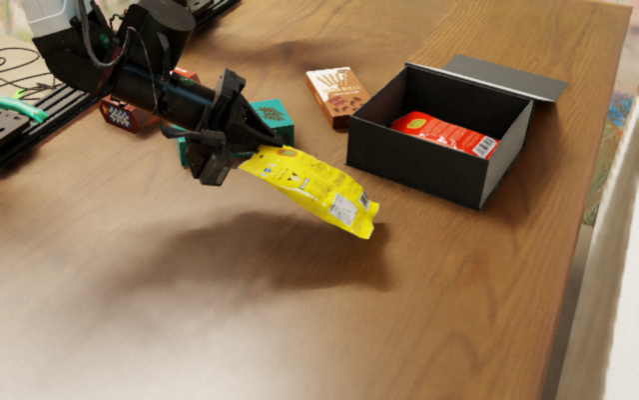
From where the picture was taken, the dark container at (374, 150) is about 37.6 inches away.
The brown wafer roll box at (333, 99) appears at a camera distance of 43.1 inches.
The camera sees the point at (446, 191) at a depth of 36.5 inches.
